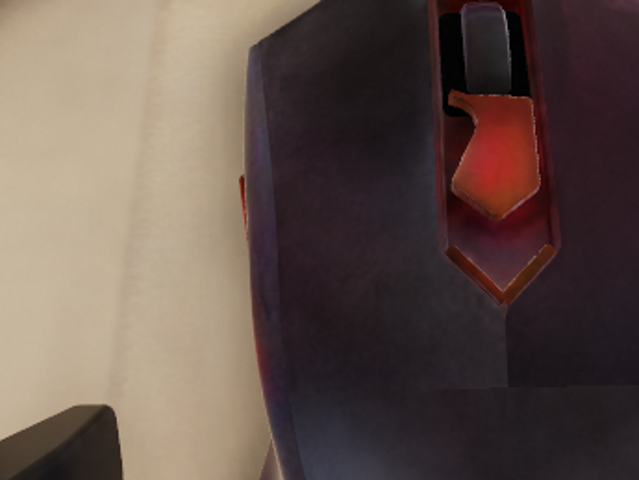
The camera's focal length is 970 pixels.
Prompt: Depth to the spot at [310, 234], please.
Response: Depth: 120 mm.

Prompt: Which is further into the scene, the spot at [112, 265] or the spot at [597, 273]?
Response: The spot at [112, 265] is deeper.

Prompt: distance from the spot at [262, 356] to the spot at [606, 195]?
Response: Just about 46 mm.

Prompt: How far apart, point to point, are the spot at [191, 63] and the spot at [597, 273]?
Response: I get 80 mm.

Prompt: I need to know which is nearer the camera, the spot at [262, 356] or the spot at [67, 201].
Response: The spot at [262, 356] sits closer.

Prompt: distance camera the spot at [191, 63]
Response: It's 161 mm away.

Prompt: depth of the spot at [606, 195]
Response: It's about 115 mm away.

